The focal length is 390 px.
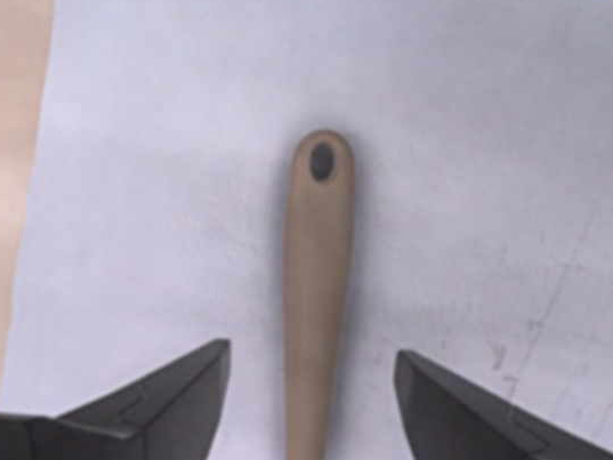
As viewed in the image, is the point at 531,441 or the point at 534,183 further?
the point at 534,183

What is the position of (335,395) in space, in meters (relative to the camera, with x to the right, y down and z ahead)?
(0.010, 0.067, 0.152)

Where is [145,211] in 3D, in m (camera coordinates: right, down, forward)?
(-0.060, -0.006, 0.140)

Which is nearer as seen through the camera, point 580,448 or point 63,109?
point 580,448

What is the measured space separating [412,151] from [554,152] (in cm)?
4.9

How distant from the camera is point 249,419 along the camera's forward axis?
5.98 inches

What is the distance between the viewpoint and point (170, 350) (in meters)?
0.147

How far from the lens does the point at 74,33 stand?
13.2cm

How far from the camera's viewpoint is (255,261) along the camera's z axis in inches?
5.67

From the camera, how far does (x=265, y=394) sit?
0.151 metres

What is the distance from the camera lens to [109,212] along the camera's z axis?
14.0 cm

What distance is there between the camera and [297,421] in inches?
5.30

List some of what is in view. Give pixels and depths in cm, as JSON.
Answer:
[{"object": "brown-handled ladle", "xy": [322, 247], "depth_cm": 12.6}]

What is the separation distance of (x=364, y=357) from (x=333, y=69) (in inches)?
4.17

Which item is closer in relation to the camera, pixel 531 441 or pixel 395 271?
pixel 531 441

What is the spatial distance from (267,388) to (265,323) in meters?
0.028

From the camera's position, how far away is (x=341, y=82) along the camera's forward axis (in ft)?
0.452

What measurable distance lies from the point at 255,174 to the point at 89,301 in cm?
8.1
